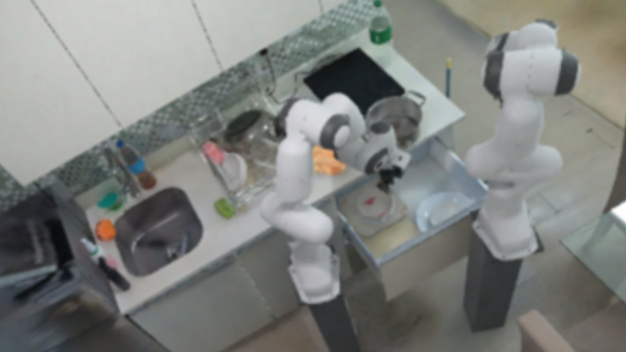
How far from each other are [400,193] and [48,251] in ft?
5.12

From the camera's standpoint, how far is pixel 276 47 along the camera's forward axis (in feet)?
7.84

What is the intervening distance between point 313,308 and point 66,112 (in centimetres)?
117.3

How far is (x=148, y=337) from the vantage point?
7.693 ft

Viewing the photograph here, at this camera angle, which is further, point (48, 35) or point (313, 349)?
point (313, 349)

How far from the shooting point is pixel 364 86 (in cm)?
247.3

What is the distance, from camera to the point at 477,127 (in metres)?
3.38

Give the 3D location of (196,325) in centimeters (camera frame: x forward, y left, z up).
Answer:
(244.9, 53.0, -68.2)

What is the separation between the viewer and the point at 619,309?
2.20m

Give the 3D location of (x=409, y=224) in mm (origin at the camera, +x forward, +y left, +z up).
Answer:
(2539, -415, -217)

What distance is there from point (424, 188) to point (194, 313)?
1.19m

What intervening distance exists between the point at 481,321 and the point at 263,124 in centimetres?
133.0

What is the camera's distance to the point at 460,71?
3658mm

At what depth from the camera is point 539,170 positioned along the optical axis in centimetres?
169.8

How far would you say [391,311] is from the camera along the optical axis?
2.82 meters

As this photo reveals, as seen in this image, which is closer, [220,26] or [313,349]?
[220,26]
